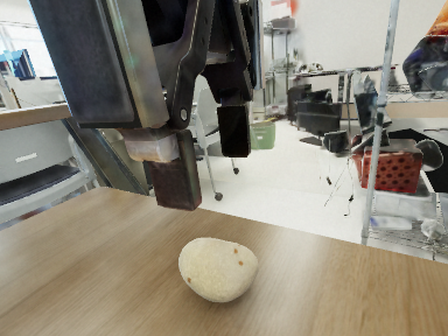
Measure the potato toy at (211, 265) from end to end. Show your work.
Real size ≈ 5.0 cm
Edge pixels: (182, 251), (250, 285)
Size in the image = √((250 - 182)² + (285 - 251)²) = 76 px
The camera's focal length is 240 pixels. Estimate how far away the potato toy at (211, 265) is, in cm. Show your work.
Distance from the camera = focal length × real size / size in the image = 240 × 5.0 / 76 = 15.8 cm
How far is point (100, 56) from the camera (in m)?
0.06
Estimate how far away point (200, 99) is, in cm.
157.7
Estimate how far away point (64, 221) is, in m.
0.28
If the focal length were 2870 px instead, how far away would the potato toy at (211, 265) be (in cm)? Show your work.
Distance from the camera = focal length × real size / size in the image = 2870 × 5.0 / 76 = 188.8 cm
